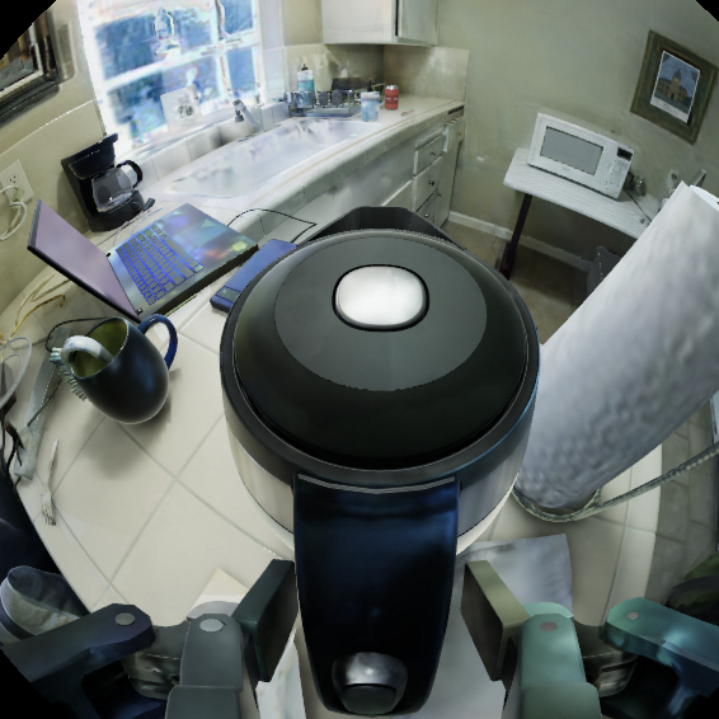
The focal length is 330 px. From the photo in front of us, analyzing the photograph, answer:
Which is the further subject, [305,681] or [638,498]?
[638,498]

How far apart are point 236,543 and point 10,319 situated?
2.778ft

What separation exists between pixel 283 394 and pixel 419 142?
1510 mm

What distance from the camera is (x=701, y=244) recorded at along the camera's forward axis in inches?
3.06

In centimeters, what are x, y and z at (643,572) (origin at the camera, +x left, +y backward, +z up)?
(-29.1, -19.7, -22.5)

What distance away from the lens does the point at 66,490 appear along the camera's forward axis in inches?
10.92

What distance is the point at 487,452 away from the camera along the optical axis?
75mm

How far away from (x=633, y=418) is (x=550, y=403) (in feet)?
0.221

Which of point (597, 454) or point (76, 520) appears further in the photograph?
point (76, 520)

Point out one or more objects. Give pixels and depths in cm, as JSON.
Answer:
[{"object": "dark mug", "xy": [122, 394], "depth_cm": 27.2}, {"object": "black coffee maker", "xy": [94, 158], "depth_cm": 50.3}, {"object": "dish rack", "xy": [325, 111], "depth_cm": 121.8}, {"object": "white microwave", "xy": [590, 146], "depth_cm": 105.7}, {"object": "laptop", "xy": [161, 276], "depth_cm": 47.1}, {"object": "glass kettle", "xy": [341, 419], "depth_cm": 7.5}]

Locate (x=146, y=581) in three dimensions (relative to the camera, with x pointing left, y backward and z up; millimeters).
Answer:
(217, -230, -222)

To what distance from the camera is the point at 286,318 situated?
90 millimetres

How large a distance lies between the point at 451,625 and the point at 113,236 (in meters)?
0.984

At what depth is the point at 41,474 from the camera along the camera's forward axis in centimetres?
28.5

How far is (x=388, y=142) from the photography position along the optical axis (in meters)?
0.953

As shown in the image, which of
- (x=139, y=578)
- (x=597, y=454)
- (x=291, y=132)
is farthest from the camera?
(x=291, y=132)

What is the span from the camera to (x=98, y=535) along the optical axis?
0.251 meters

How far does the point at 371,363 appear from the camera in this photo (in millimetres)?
80
